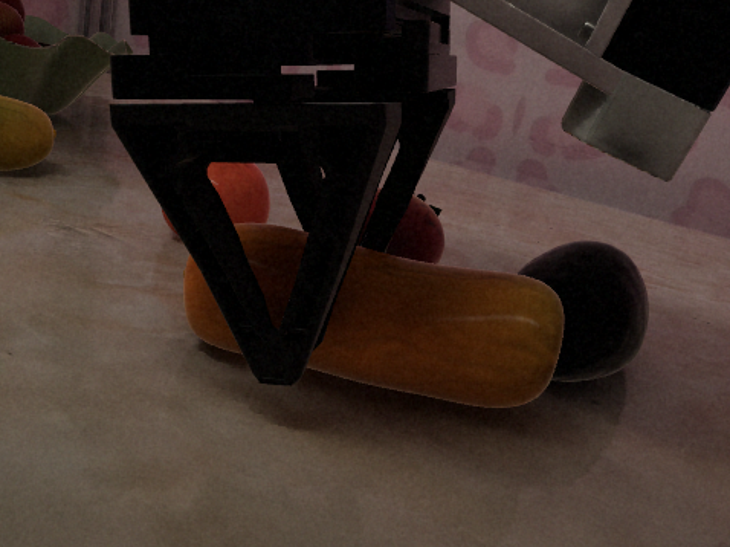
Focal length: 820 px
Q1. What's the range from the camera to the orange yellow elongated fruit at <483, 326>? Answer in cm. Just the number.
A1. 23.8

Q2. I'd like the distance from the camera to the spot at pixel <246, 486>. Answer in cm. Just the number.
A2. 19.3

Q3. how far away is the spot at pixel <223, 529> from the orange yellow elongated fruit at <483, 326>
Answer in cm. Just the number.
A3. 9.8

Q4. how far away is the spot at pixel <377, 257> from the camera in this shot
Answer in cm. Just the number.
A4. 25.7

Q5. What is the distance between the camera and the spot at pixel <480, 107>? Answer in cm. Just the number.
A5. 80.8

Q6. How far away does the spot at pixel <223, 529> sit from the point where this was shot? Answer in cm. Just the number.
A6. 17.6

